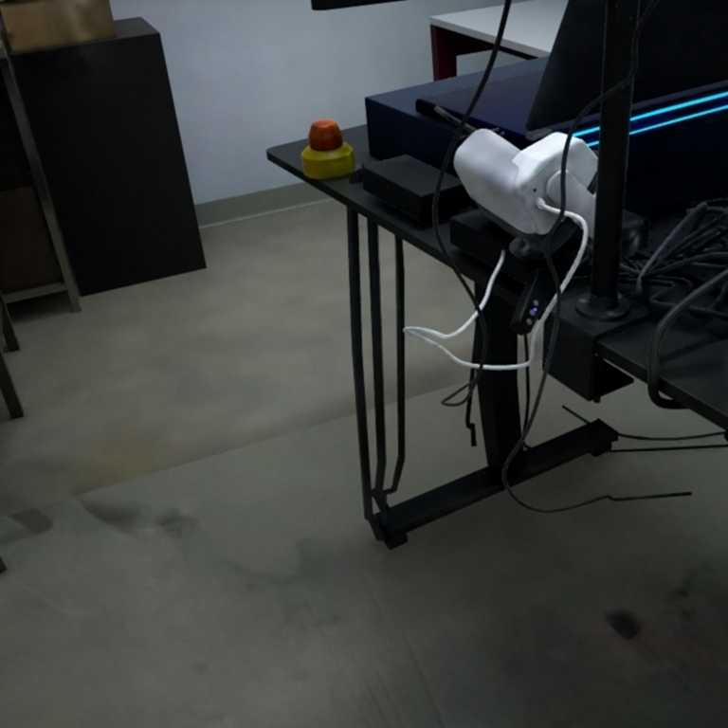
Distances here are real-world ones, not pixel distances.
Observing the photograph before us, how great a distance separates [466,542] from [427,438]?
366mm

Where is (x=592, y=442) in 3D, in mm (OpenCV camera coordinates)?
(511, 174, 1847)

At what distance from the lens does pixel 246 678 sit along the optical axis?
1463 mm

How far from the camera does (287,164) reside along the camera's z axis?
140.9 cm

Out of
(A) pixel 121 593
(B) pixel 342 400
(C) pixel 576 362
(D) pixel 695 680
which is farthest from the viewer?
(B) pixel 342 400

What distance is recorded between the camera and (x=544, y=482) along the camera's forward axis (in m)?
1.839

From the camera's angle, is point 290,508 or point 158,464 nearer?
point 290,508

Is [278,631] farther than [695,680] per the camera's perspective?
Yes

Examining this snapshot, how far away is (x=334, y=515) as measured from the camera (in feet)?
5.924

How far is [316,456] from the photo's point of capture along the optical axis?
1.988 metres

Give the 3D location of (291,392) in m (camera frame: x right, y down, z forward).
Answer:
(-0.196, 0.078, 2.234)

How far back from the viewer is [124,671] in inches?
58.92

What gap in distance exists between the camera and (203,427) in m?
2.128

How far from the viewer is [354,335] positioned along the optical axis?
1422 mm

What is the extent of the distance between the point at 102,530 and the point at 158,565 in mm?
191

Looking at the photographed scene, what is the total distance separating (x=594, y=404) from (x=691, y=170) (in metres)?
1.051

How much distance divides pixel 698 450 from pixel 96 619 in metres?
1.347
